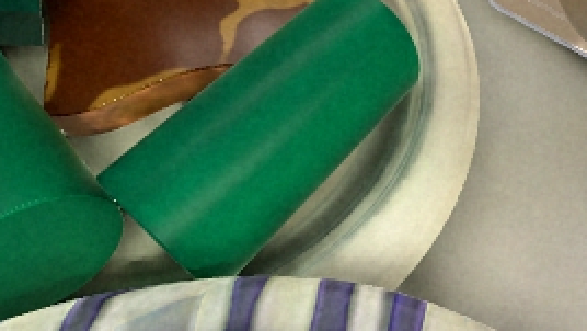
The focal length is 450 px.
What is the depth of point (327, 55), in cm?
8.2
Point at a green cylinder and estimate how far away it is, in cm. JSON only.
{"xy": [185, 167], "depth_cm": 7.0}
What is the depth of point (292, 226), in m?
0.092
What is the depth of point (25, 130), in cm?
7.8
